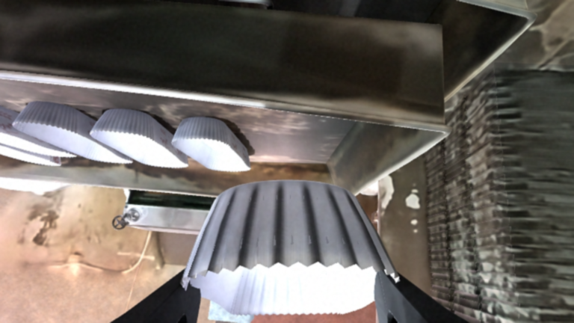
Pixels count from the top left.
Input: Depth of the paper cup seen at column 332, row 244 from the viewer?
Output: Around 8.0cm.
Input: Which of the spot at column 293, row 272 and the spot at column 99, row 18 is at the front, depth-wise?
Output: The spot at column 99, row 18 is nearer the lens.
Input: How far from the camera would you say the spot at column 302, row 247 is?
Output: The spot at column 302, row 247 sits about 7.9cm away.
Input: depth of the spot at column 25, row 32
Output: Roughly 16.9cm.
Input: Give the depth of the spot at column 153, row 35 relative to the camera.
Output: 17.4cm.
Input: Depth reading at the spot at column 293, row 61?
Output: 17.7cm or so.
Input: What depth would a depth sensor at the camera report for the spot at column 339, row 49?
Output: Somewhere near 18.2cm.
